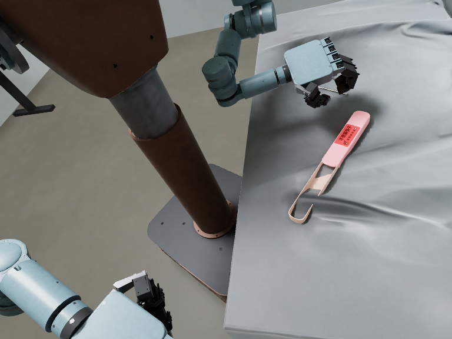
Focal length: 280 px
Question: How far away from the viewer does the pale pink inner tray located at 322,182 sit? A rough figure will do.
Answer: 66 centimeters.

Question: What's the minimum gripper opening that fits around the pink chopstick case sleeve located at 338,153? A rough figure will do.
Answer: 4 centimeters.

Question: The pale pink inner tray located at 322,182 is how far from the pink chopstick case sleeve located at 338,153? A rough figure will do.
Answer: 8 centimeters.

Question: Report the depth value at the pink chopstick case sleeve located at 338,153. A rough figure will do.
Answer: 67 centimeters.

